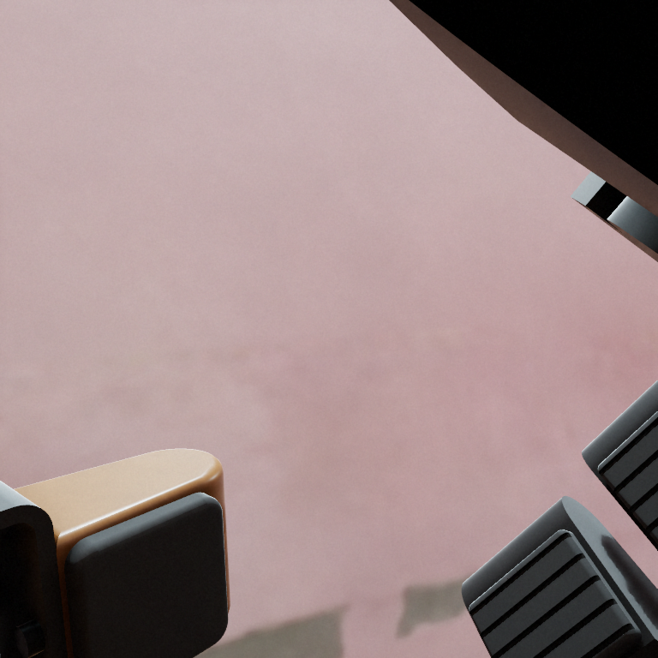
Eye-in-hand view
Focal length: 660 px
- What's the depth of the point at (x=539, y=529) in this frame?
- The camera is 103mm from the point at (x=539, y=529).
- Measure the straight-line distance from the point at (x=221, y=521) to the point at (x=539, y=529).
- I'd say 49mm.
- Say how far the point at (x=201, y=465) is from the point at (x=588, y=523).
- Around 60mm.
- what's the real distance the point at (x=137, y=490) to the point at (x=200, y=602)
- approx 17mm
